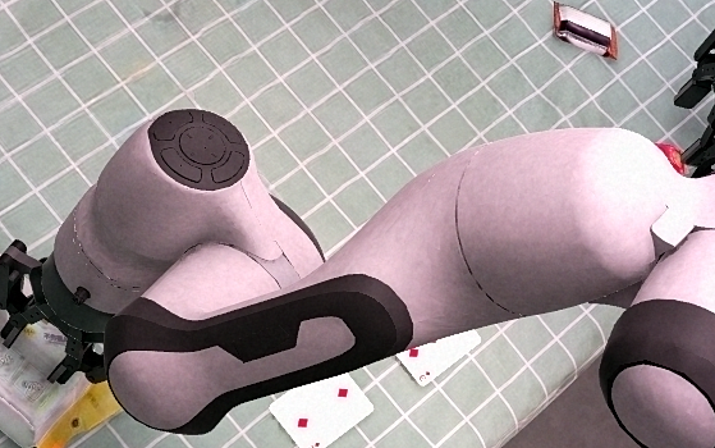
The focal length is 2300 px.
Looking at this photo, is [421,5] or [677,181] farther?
[421,5]

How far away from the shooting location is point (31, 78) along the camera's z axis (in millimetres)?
1987

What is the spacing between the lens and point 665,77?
2333 mm

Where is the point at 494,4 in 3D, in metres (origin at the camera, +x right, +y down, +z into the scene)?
(0.135, -0.216, 2.273)

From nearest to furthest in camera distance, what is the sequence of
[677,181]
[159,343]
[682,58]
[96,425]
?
[677,181]
[159,343]
[96,425]
[682,58]

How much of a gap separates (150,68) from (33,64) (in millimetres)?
110

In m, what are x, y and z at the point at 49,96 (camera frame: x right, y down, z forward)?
(-0.266, -0.110, 1.987)

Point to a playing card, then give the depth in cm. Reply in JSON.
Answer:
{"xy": [298, 410], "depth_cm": 194.8}

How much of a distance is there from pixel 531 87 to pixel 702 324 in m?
0.994

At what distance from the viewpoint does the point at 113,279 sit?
1621 mm

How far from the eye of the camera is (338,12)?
2.179 meters

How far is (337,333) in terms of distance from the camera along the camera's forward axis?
142.6 centimetres

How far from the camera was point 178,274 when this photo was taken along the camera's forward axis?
1550mm

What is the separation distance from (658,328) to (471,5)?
102.4cm

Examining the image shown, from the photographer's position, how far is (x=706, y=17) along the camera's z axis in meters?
2.399

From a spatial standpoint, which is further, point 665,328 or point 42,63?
point 42,63

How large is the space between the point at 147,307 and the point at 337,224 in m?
0.560

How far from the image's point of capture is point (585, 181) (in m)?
1.325
